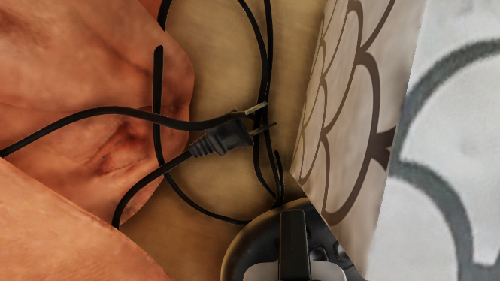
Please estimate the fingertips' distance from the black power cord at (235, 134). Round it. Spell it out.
Six centimetres
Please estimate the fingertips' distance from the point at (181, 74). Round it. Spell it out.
Ten centimetres
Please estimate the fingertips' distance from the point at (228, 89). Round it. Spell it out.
Nine centimetres
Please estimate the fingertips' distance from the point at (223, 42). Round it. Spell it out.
Twelve centimetres
